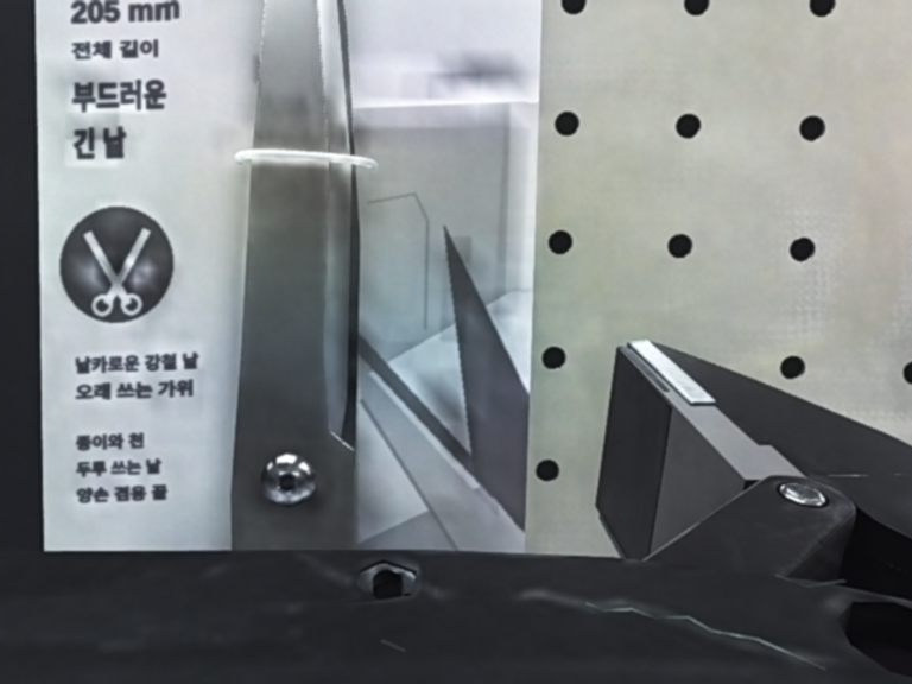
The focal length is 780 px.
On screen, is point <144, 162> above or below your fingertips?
In the picture, point <144, 162> is above the fingertips.
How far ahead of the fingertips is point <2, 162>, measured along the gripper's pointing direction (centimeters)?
16.2 centimeters along the approach axis.
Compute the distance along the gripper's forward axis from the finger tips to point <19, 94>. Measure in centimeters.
17.0 centimeters along the approach axis.
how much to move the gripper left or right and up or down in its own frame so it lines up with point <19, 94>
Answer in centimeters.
It's 10.7 centimeters left and 4.1 centimeters up.
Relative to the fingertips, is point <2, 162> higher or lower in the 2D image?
In the 2D image, point <2, 162> appears higher than the fingertips.
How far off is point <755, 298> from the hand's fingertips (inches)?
5.0 inches away.
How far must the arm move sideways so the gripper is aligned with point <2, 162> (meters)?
Close to 0.113 meters left.
